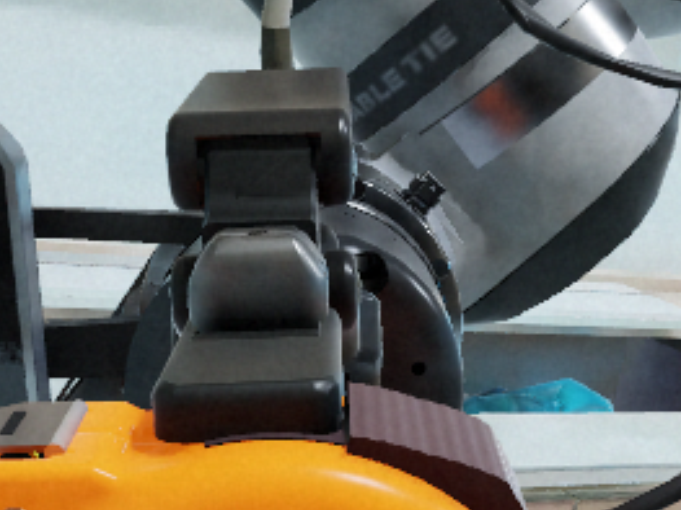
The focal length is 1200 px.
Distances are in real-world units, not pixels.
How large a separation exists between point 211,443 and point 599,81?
261 millimetres

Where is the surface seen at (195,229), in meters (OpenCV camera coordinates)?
(-0.036, -0.006, 0.301)

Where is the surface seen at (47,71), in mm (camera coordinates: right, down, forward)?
(-280, -175, 1167)

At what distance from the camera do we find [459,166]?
1.224 feet

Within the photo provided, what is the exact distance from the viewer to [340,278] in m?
0.173

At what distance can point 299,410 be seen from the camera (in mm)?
135

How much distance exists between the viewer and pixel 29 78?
3.812ft

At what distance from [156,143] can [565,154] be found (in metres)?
0.903

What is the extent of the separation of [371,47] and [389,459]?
249 millimetres

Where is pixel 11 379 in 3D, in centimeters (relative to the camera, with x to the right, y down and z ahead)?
(-7.7, 2.9, 28.2)

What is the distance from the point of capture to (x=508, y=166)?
36.8 cm

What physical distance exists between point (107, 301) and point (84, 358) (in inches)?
25.96

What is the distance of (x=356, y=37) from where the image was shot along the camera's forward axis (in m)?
0.367

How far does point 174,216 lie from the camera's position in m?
0.300

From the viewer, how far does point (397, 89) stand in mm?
367

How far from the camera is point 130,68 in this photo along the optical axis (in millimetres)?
1200
